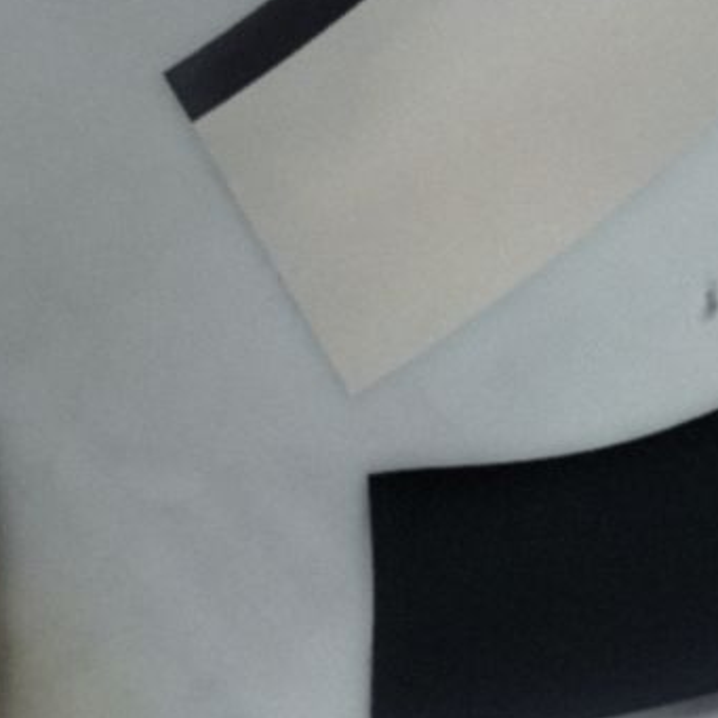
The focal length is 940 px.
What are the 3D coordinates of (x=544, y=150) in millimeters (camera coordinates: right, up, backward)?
(53, 60, -276)

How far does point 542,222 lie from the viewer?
27.6cm

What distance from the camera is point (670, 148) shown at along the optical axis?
0.277m

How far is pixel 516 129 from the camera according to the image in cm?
27.5

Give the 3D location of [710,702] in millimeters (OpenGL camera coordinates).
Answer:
(104, -102, -283)

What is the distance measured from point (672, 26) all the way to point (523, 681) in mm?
194

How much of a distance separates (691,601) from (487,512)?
0.215 ft

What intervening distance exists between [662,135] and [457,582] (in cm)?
14.2

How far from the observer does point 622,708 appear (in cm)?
28.0

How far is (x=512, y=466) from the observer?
0.277 m

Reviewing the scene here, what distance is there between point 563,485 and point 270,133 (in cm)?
13.3

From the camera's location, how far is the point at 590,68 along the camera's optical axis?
0.276 m

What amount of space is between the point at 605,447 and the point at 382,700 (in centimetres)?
10.0

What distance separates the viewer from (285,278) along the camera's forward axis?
275 mm

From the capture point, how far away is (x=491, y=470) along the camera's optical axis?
0.277m

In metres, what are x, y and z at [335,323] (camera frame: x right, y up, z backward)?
(-0.007, 0.010, -0.276)

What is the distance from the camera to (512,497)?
277 millimetres
